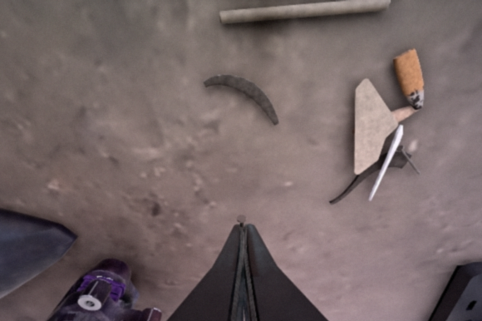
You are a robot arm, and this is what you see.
TCP aim correction toward the orange cigarette butt seen at (410, 70): 90 mm right, 68 mm up
jaw tip to the dark curved strip seen at (229, 81) distance: 83 mm
the thin wooden stick seen at (350, 6) lateral side relative to the gripper: right
required vertical fingertip shift to the thin wooden stick seen at (350, 6), wrist frame: 96 mm up
TCP to the orange cigarette butt seen at (410, 70) along tool axis: 49 mm
